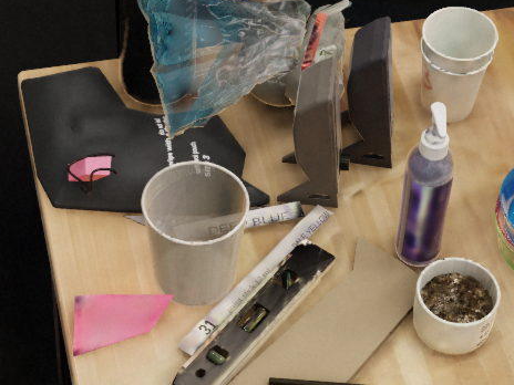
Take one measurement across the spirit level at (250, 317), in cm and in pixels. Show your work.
True size: about 4.2 cm
Opposite edges: (238, 306), (270, 336)
Size in pixels = sqrt((270 - 238)^2 + (336 - 306)^2) = 44 px
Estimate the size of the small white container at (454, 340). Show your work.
True size: about 9.3 cm
Opposite edges: (440, 351), (468, 259)
Size in pixels = sqrt((468 - 440)^2 + (351 - 259)^2) = 96 px
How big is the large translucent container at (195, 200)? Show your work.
True size: about 14.2 cm
Opposite edges: (194, 161), (194, 307)
Size in pixels = 307 - 161 = 146 px
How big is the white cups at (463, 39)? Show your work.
True size: about 8.1 cm
Opposite edges: (424, 39), (498, 39)
Size in pixels = 498 - 424 = 74 px
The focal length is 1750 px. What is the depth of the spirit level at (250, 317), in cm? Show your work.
Depth = focal length * true size / size in pixels = 1750 * 4.2 / 44 = 167.0 cm
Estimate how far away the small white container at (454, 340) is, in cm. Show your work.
Depth = focal length * true size / size in pixels = 1750 * 9.3 / 96 = 169.5 cm
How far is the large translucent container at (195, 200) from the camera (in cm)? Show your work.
Depth = focal length * true size / size in pixels = 1750 * 14.2 / 146 = 170.2 cm
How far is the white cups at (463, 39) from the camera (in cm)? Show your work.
Depth = focal length * true size / size in pixels = 1750 * 8.1 / 74 = 191.6 cm
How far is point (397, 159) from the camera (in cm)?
183.7
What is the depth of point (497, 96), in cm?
190.9
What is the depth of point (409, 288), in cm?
171.7
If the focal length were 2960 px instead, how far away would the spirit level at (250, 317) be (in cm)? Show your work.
Depth = focal length * true size / size in pixels = 2960 * 4.2 / 44 = 282.5 cm
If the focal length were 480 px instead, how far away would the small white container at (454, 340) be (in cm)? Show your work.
Depth = focal length * true size / size in pixels = 480 * 9.3 / 96 = 46.5 cm
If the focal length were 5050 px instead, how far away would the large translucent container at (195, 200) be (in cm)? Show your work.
Depth = focal length * true size / size in pixels = 5050 * 14.2 / 146 = 491.2 cm
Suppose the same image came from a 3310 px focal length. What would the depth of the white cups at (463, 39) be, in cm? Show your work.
Depth = focal length * true size / size in pixels = 3310 * 8.1 / 74 = 362.3 cm
